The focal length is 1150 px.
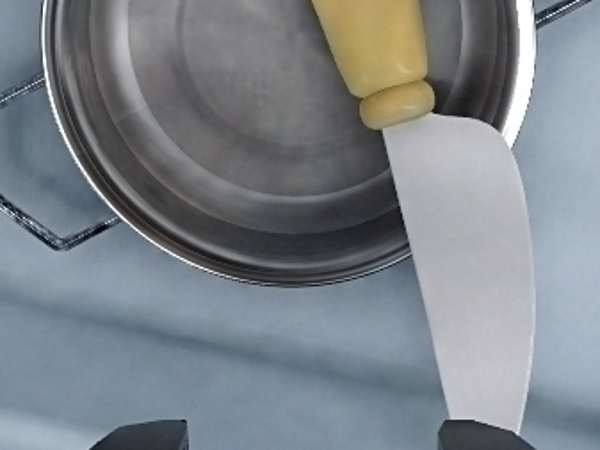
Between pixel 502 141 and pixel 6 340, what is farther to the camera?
pixel 6 340

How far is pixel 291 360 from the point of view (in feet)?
0.93

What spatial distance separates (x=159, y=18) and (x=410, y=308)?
92 mm

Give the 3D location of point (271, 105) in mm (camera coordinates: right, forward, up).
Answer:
(-7, 268, 28)

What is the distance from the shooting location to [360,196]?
273 mm

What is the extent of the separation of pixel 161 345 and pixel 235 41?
74 millimetres

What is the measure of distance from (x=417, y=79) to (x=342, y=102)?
0.03 metres

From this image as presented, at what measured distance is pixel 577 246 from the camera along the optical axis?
275 mm

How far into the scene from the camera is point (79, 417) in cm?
23.9

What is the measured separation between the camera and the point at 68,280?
0.932 feet

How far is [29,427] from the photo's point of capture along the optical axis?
0.23 m

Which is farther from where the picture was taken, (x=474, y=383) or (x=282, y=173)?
(x=282, y=173)

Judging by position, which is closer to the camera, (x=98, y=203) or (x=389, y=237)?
(x=389, y=237)

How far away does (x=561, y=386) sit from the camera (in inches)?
11.26

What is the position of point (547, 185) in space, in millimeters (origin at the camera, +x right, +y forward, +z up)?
(58, 271, 9)

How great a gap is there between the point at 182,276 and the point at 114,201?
0.04 m

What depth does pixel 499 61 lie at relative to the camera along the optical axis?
247 millimetres
